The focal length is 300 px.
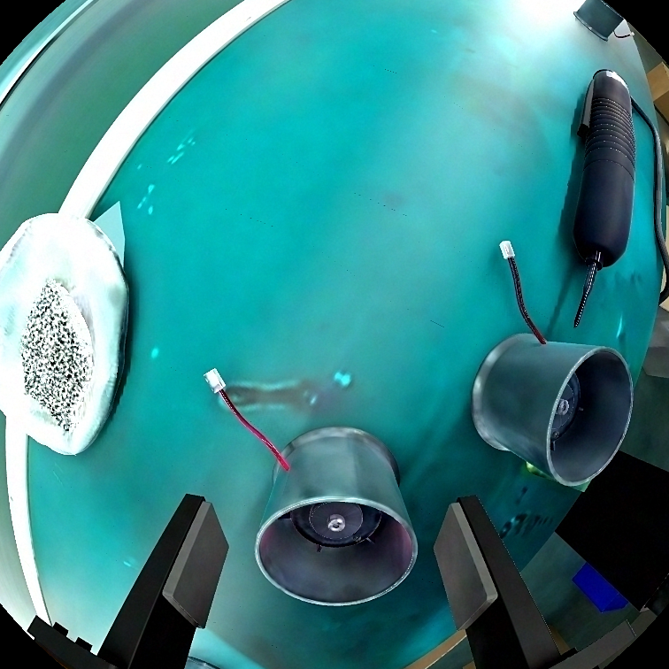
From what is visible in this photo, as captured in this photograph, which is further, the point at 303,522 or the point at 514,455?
the point at 514,455

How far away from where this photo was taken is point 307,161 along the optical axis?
0.408 feet

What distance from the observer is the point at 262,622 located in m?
0.129

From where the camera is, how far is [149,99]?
0.120 m

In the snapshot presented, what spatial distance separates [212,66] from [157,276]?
145mm

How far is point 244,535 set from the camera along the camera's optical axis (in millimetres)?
128

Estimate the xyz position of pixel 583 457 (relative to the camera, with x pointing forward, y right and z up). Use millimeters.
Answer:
(85, 104, -52)

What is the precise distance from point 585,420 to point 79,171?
1.098 feet

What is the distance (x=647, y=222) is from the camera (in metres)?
0.123

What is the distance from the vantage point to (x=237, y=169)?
0.125 m

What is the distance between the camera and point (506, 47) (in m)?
0.122

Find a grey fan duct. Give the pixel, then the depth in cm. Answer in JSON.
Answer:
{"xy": [312, 548], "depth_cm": 10.4}

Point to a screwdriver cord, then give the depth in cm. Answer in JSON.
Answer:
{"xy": [665, 290], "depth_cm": 11.9}

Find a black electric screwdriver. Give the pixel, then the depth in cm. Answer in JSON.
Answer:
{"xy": [602, 203], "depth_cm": 9.2}

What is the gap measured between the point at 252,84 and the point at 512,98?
0.163m

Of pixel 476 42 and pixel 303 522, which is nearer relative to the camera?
pixel 303 522

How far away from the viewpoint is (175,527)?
6.4 centimetres

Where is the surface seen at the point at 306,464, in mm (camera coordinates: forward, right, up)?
(98, -10, -46)

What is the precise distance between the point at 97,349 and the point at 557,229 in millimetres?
257
